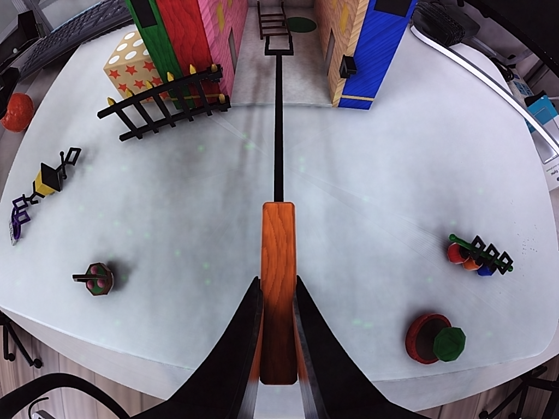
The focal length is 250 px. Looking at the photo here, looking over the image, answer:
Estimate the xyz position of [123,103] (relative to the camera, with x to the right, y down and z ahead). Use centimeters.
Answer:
(-11.4, -7.8, 14.4)

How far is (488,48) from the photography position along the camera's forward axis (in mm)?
257

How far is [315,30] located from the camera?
23.5cm

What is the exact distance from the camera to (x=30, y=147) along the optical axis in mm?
196

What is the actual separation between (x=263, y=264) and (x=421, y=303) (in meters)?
0.135

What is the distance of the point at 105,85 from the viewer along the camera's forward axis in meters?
0.218

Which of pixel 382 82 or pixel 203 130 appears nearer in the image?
pixel 203 130

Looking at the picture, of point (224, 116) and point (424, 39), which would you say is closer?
point (224, 116)

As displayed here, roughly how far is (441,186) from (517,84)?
430 mm

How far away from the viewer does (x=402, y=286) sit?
0.517 ft

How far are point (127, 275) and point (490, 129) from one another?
0.394 metres

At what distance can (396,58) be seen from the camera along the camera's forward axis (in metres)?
0.231

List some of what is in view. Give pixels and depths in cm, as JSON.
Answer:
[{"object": "wooden-handled utensil", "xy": [283, 269], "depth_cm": 9.2}, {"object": "gate", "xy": [180, 97], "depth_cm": 16.1}, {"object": "black keyboard", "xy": [116, 15], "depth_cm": 23.6}, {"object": "tree", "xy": [429, 341], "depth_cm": 13.5}, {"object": "purple toy glasses", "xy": [13, 224], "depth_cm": 15.8}]

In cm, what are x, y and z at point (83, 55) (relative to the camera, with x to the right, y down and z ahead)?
(-30.7, -24.2, 24.6)

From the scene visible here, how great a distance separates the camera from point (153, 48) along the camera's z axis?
0.432 feet

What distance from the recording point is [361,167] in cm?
18.5

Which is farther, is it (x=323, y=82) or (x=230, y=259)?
(x=323, y=82)

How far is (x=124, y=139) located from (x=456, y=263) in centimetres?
29.4
